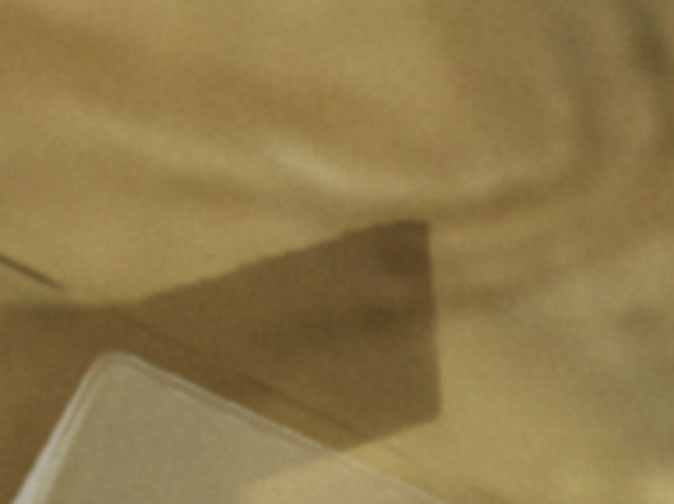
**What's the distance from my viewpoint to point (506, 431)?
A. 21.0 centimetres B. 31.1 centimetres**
A.

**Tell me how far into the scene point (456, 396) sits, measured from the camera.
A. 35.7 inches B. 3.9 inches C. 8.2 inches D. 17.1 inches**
C.

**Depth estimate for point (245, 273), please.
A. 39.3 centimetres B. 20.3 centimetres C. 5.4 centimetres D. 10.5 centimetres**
B.

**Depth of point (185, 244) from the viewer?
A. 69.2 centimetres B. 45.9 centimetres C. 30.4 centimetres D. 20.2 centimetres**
D.

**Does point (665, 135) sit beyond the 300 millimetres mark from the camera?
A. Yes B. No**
B.

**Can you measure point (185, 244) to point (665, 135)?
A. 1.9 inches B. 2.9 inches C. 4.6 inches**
A.

